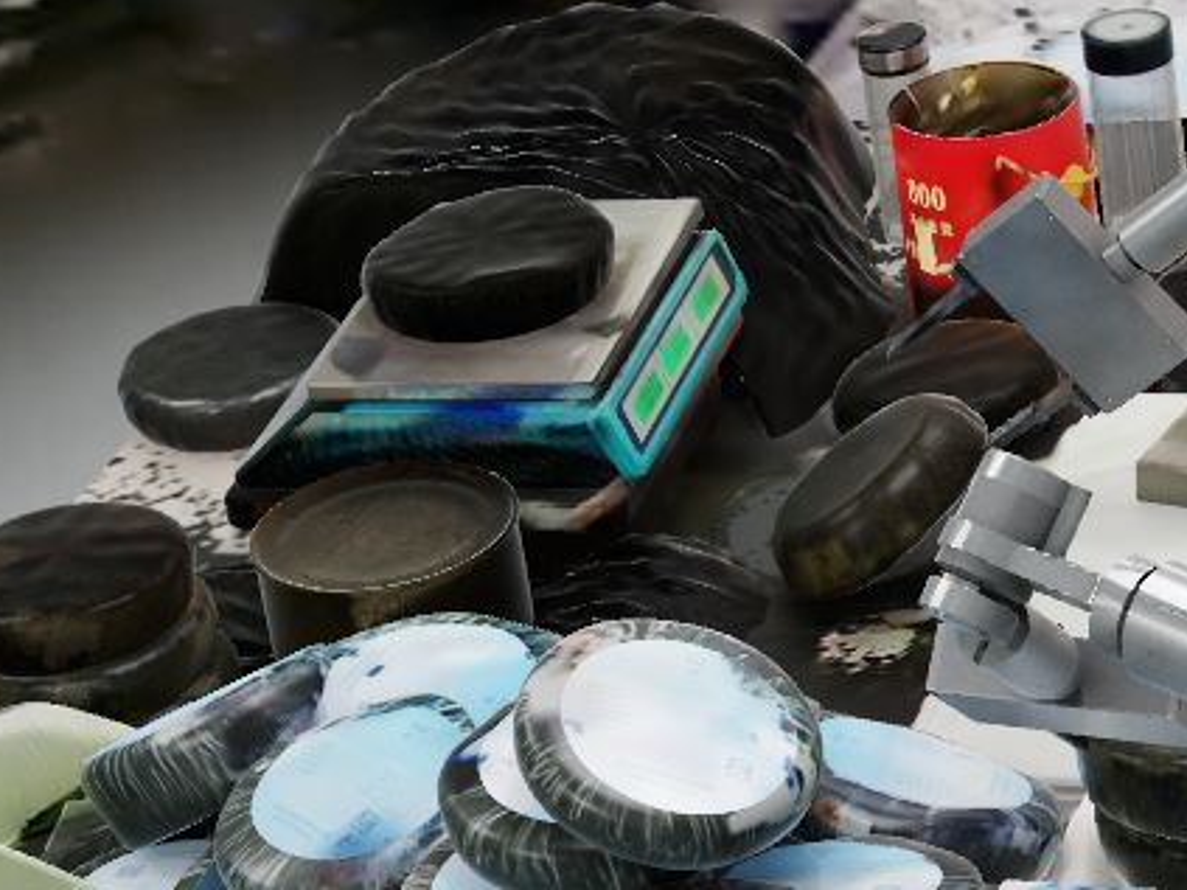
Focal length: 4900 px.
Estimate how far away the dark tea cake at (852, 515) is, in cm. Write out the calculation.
True span ≈ 18.9 cm
Endpoints: (783, 578), (970, 409)
Span in pixels = √((970 - 783)² + (578 - 409)²) = 252 px
Distance = focal length × true span / span in pixels = 4900 × 18.9 / 252 = 367.5 cm
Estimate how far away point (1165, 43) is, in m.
4.114
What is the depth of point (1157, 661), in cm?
275.9
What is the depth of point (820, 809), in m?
3.225
